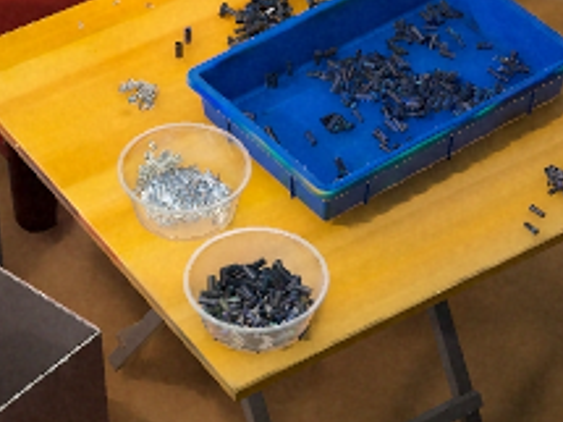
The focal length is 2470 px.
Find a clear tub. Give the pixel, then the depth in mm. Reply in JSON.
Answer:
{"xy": [174, 226], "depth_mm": 2540}

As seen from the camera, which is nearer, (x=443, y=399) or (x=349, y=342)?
(x=349, y=342)

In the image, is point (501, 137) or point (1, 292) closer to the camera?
point (501, 137)

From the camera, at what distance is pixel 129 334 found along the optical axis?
3.008m

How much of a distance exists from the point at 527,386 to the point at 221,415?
0.387 m

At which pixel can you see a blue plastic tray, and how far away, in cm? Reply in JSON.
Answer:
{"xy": [247, 61], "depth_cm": 270.7}

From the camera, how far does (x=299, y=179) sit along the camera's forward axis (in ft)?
8.385

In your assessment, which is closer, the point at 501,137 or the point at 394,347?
the point at 501,137

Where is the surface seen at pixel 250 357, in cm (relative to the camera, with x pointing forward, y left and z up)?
(245.1, 3.1, -14.6)

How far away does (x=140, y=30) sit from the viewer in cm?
281.4

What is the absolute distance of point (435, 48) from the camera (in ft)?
9.160

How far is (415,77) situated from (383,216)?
209 mm

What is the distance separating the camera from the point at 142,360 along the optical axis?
312.2 centimetres

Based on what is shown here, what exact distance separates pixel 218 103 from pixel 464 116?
0.263 meters

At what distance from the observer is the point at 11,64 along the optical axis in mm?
2769

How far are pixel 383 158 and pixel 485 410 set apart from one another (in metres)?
0.597

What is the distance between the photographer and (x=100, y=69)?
108.82 inches

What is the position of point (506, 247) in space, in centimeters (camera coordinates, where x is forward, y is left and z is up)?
(256.6, -23.5, -3.8)

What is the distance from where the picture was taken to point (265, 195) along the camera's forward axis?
2.620 meters
